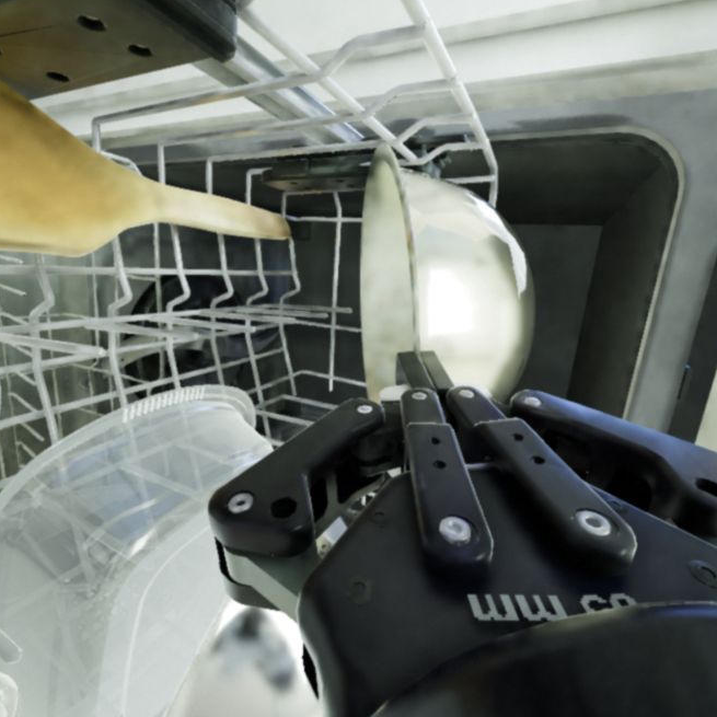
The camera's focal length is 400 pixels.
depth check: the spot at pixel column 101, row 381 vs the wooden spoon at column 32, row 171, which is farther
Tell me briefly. The spot at pixel column 101, row 381, I'd say.
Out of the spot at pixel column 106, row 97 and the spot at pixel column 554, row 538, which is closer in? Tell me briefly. The spot at pixel column 554, row 538, I think.
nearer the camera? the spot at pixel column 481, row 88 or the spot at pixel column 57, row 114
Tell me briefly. The spot at pixel column 481, row 88.
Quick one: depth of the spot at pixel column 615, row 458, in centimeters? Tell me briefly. Close to 10.7 centimeters.
